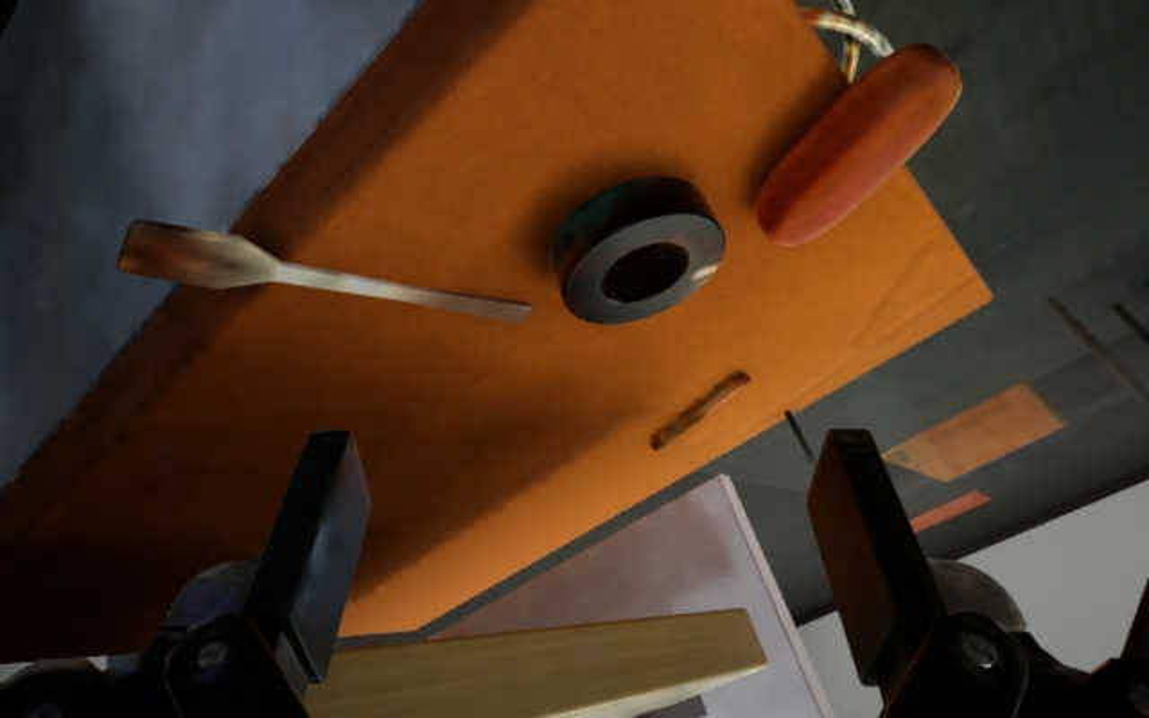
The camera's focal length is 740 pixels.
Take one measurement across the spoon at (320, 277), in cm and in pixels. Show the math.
Actual size ≈ 14.5 cm
Edge pixels: (122, 244), (530, 312)
Size in the image = √((530 − 122)² + (312 − 244)²) = 414 px
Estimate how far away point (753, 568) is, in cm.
41.1
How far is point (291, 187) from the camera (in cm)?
24.8
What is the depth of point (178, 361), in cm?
27.5
